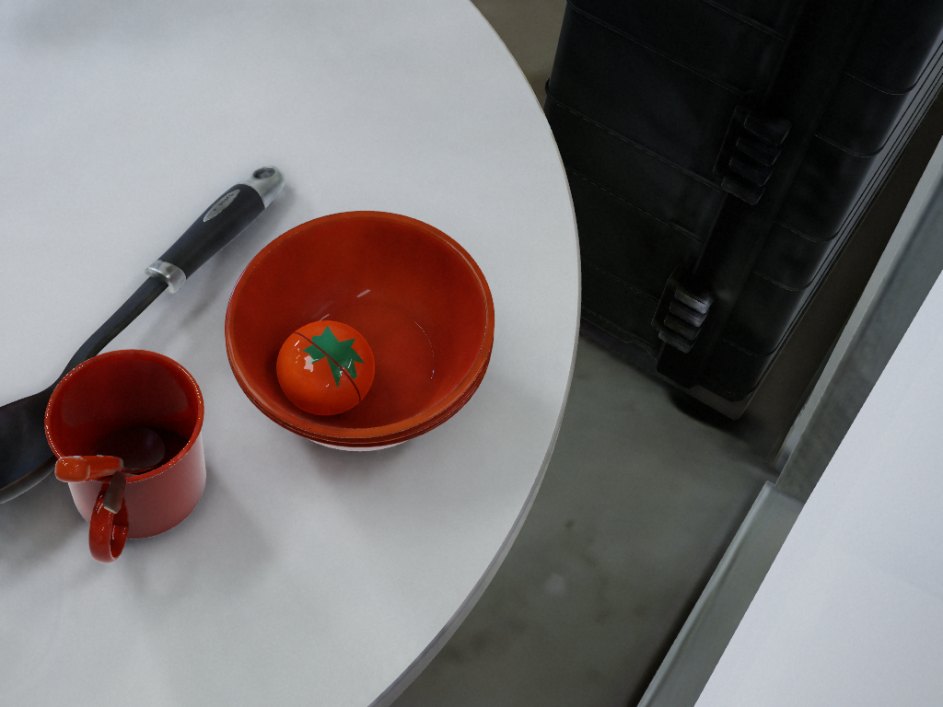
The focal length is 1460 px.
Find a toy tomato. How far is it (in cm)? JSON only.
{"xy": [339, 368], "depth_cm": 86.8}
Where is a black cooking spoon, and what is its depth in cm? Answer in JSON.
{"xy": [27, 463], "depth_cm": 88.2}
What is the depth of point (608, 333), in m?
1.82
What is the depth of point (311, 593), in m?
0.85
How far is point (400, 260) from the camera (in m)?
0.93
